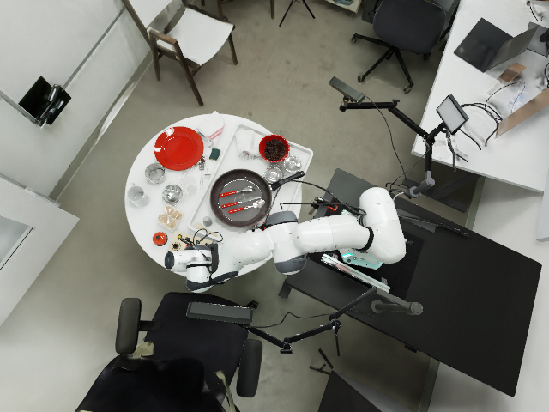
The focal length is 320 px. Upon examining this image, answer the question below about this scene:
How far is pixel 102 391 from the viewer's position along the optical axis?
4.356ft

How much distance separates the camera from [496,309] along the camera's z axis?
4.585 ft

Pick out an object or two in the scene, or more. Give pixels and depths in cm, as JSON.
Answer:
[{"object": "black frying pan", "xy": [244, 176], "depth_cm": 168.1}, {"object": "small silver bowl", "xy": [176, 193], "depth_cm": 163.9}, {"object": "red plate", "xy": [177, 155], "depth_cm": 170.2}, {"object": "white cloth", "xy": [245, 147], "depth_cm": 167.4}, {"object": "silver metal container", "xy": [153, 171], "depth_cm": 167.0}, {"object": "armchair", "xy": [199, 27], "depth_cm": 238.1}]

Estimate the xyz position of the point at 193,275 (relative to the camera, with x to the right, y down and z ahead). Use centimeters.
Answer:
(-30.7, 26.2, 121.3)

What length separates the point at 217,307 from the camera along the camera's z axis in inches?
33.62

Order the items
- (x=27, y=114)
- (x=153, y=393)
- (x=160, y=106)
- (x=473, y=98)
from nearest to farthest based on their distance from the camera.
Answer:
(x=153, y=393), (x=27, y=114), (x=473, y=98), (x=160, y=106)

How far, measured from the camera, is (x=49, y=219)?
2.003 metres

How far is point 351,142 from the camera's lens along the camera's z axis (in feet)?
8.637

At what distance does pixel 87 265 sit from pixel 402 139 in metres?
2.596

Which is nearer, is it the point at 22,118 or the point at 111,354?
the point at 22,118

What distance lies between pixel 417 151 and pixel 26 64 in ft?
7.077

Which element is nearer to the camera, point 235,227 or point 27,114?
point 235,227

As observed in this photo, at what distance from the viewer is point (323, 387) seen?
2103 mm

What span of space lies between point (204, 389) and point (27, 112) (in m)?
1.775

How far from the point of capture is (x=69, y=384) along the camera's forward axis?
2.003 m

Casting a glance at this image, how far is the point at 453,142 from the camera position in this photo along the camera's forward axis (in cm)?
185.3

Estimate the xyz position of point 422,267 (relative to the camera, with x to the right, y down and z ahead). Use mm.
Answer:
(658, 273, 1424)

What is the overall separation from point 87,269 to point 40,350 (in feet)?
1.820
